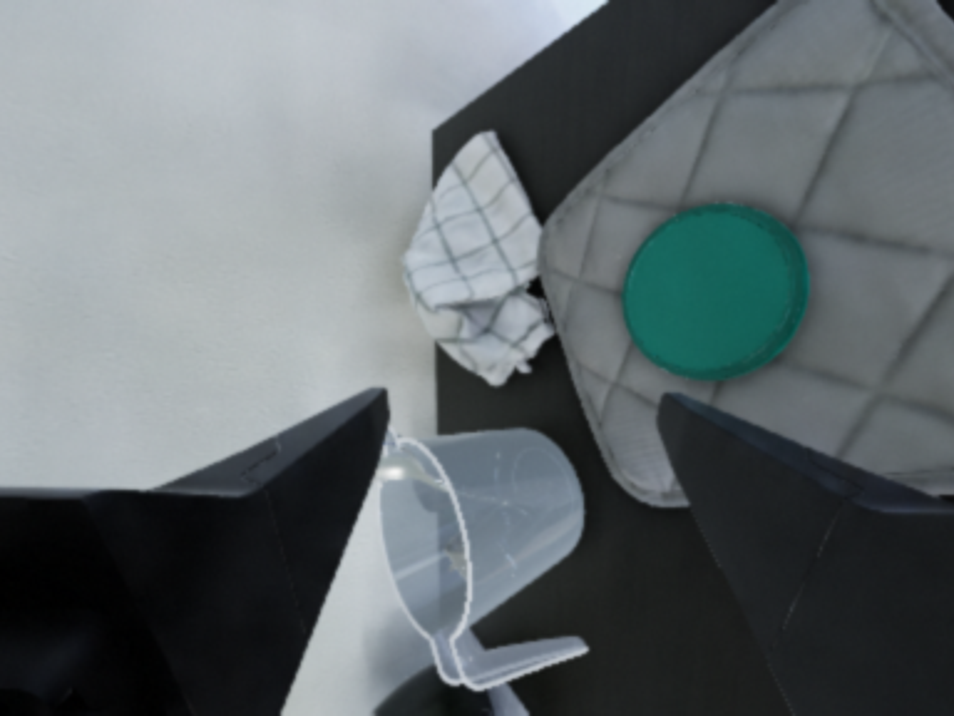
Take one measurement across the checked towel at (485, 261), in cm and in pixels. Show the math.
Physical span ≈ 11.2 cm
Edge pixels: (410, 300), (539, 235)
Span in pixels = √((539 - 410)² + (300 - 235)²) = 144 px
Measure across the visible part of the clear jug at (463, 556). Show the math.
Physical span ≈ 14.2 cm
Edge pixels: (385, 559), (568, 553)
Span in pixels = √((568 - 385)² + (559 - 553)²) = 183 px
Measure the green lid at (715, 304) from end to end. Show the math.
Physical span ≈ 8.6 cm
Edge pixels: (715, 203), (715, 380)
Span in pixels = 380 - 203 = 177 px
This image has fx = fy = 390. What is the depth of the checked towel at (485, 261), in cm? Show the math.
Distance = focal length · physical span / span in pixels = 390 · 11.2 / 144 = 30.3 cm
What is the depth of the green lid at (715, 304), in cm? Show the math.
Distance = focal length · physical span / span in pixels = 390 · 8.6 / 177 = 18.9 cm
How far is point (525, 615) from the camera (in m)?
0.37
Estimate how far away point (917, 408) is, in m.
0.14
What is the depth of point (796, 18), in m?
0.16
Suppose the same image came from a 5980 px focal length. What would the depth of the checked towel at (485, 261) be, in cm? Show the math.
Distance = focal length · physical span / span in pixels = 5980 · 11.2 / 144 = 465.1 cm
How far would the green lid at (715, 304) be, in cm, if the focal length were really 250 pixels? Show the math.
Distance = focal length · physical span / span in pixels = 250 · 8.6 / 177 = 12.1 cm
